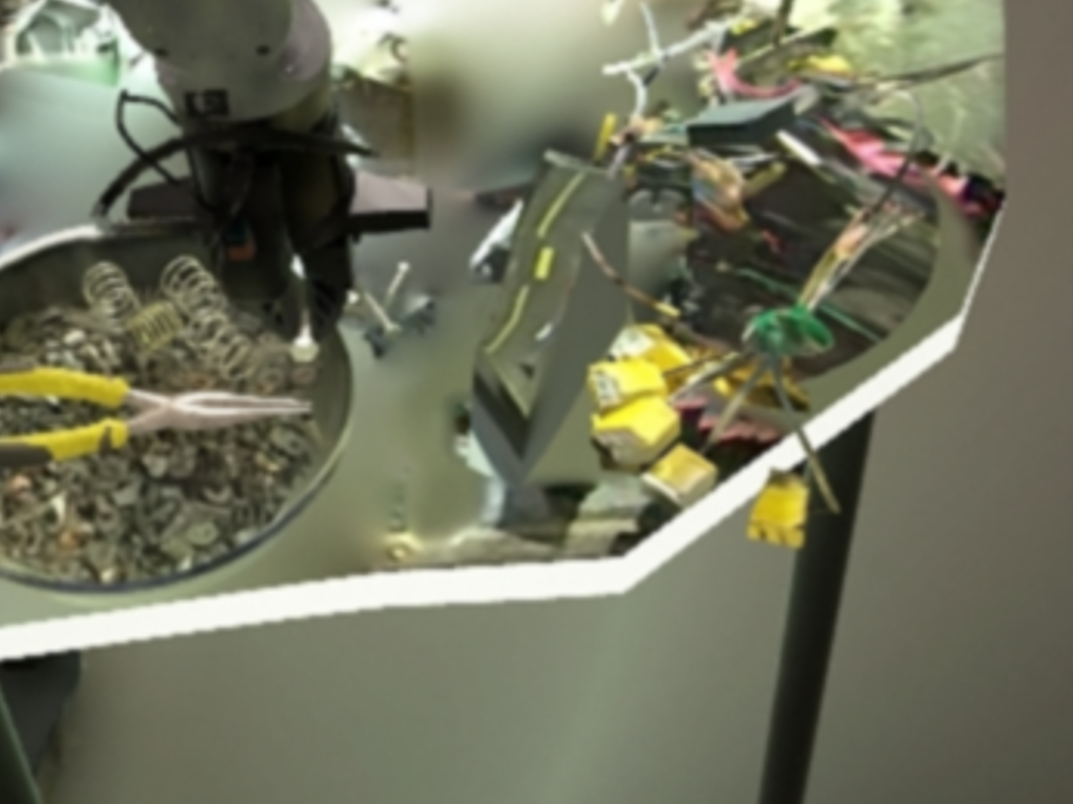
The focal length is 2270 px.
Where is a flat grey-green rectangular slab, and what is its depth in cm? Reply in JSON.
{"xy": [542, 323], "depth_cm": 117.2}
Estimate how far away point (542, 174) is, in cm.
121.3
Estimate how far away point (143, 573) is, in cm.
118.7
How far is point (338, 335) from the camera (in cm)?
122.1
